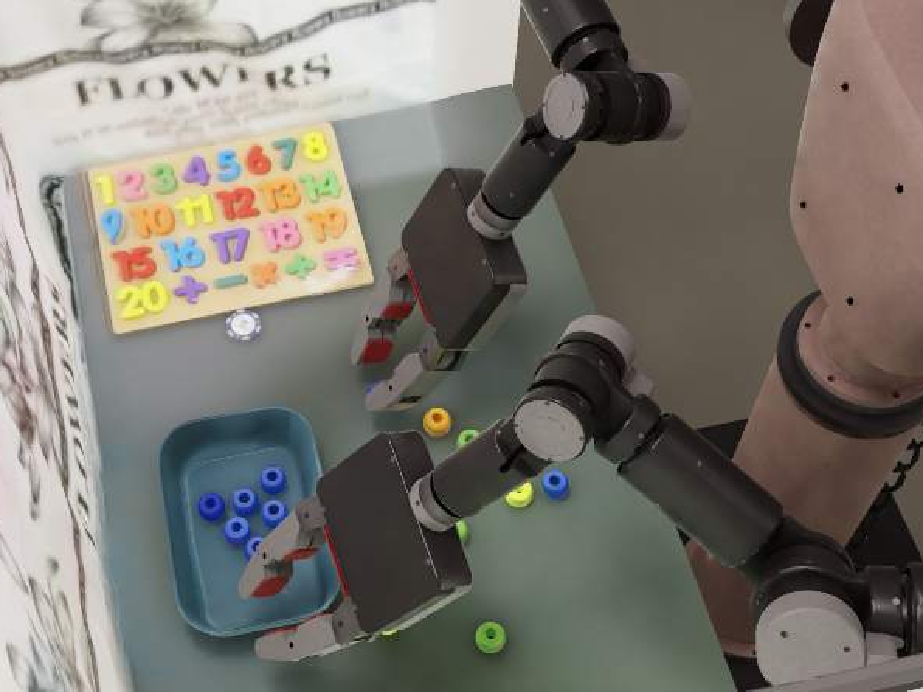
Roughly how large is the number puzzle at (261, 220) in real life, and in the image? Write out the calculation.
Physical size ≈ 29.5 cm
Opposite edges: (100, 253), (353, 202)
Apparent size = √((353 − 100)² + (253 − 202)²) = 258 px
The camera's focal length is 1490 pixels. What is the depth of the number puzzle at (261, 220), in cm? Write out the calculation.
Depth = focal length × physical size ÷ apparent size = 1490 × 29.5 ÷ 258 = 170.4 cm
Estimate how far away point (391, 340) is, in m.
1.552
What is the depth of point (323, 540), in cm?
135.6
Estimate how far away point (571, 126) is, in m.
1.251
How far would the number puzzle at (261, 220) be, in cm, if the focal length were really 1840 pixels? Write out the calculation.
Depth = focal length × physical size ÷ apparent size = 1840 × 29.5 ÷ 258 = 210.4 cm
